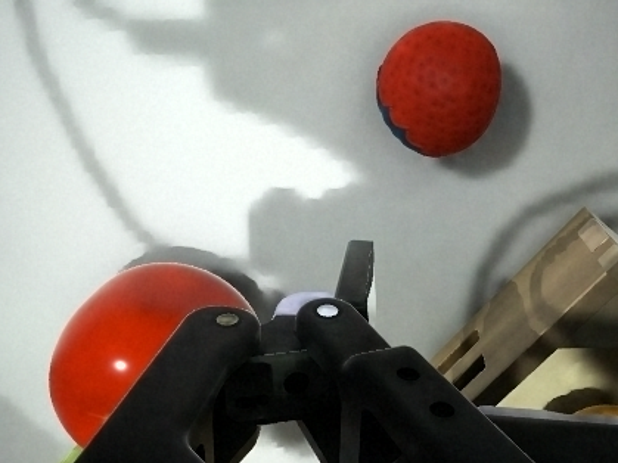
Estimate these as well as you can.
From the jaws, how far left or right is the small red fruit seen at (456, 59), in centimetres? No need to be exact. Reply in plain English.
Lining my fingers up with the small red fruit seen at (456, 59) takes a sideways move of 1 cm to the left.
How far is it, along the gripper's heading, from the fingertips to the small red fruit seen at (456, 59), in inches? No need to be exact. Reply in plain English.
The remaining forward travel before the fingers are even with the small red fruit seen at (456, 59) is 2 in.
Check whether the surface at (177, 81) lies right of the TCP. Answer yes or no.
No.
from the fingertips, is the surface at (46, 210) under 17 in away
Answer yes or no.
Yes.
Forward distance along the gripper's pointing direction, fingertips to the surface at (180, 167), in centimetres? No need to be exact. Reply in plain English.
The forward distance from the fingertips along the gripper's pointing direction to the surface at (180, 167) is 9 cm.
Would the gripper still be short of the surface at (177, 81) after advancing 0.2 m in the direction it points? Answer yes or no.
No.
